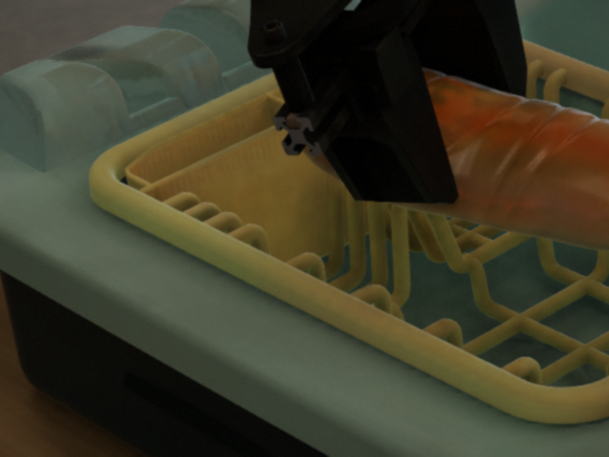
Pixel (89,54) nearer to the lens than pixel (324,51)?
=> No.
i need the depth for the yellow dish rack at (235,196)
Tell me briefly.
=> Estimated at 76.0 cm.
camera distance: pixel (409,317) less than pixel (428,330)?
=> No.
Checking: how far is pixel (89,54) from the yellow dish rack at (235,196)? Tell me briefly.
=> Looks like 6.3 cm.
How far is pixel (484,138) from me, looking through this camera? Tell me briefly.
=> Approximately 66.7 cm.
